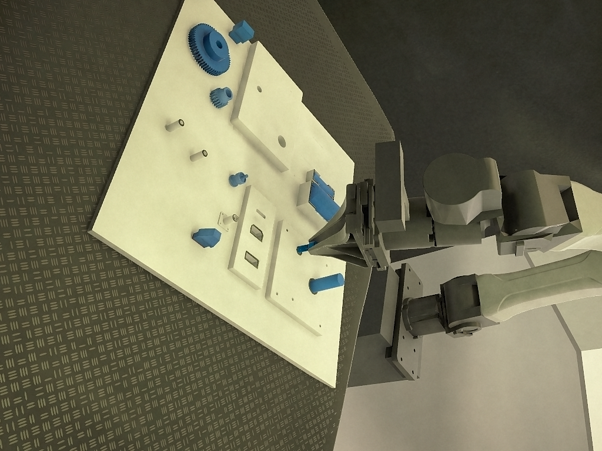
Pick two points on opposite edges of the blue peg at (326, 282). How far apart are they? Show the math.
True span ≈ 4.5 cm
Edges: (309, 287), (343, 278)
Span in pixels = √((343 - 309)² + (287 - 278)²) = 35 px
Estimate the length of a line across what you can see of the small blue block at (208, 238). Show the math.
True span ≈ 3.0 cm
Edges: (191, 238), (220, 238)
Span in pixels = 220 - 191 = 29 px
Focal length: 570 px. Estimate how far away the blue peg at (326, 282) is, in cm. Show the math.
Depth = focal length · true span / span in pixels = 570 · 4.5 / 35 = 73.3 cm
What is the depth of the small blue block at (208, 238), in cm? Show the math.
Depth = focal length · true span / span in pixels = 570 · 3.0 / 29 = 59.0 cm
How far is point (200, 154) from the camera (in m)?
0.602
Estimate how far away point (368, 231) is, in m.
0.600
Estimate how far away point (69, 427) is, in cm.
43.0
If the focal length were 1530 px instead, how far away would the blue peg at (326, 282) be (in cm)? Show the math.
Depth = focal length · true span / span in pixels = 1530 · 4.5 / 35 = 196.7 cm
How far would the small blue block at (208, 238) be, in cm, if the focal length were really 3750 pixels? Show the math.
Depth = focal length · true span / span in pixels = 3750 · 3.0 / 29 = 387.9 cm
